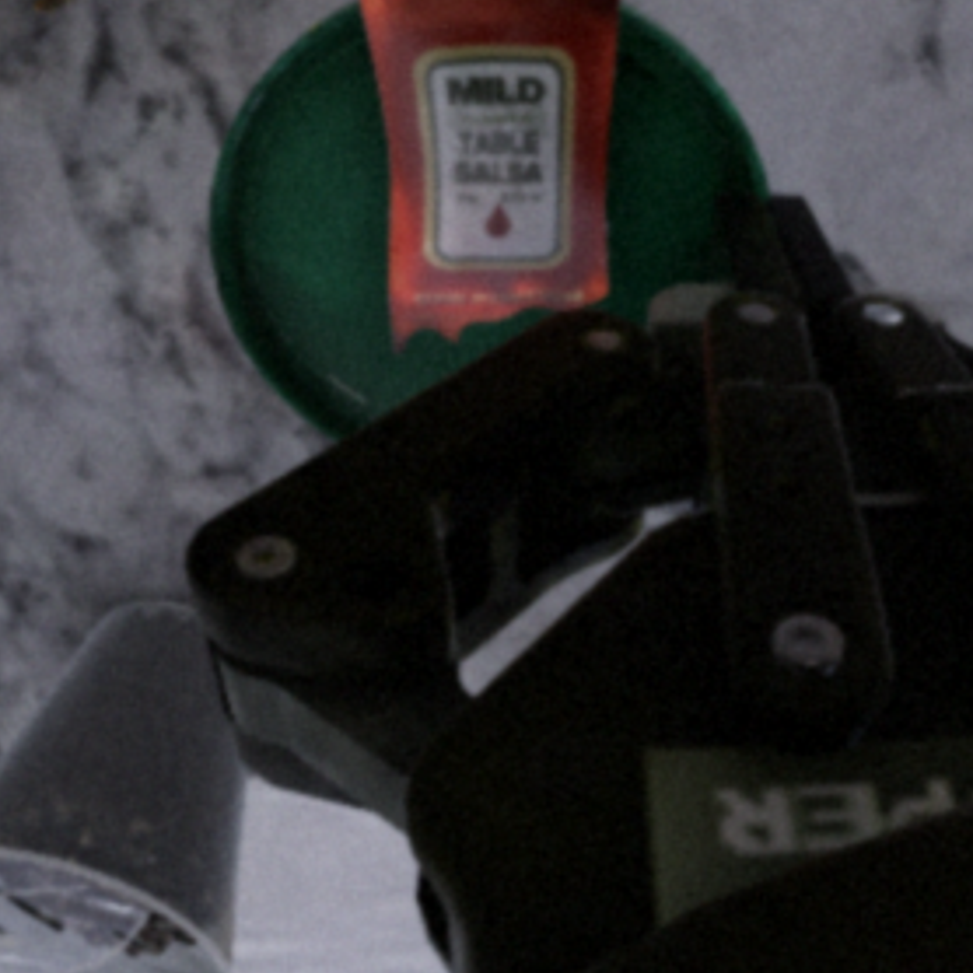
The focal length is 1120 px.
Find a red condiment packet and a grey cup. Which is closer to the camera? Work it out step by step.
Red condiment packet: at (516, 99), depth ≈ 15.0 cm
Grey cup: at (138, 869), depth ≈ 25.1 cm
Depths: 15.0 < 25.1
Answer: red condiment packet
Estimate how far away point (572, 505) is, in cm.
13.3
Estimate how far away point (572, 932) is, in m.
0.064
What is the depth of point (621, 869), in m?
0.068
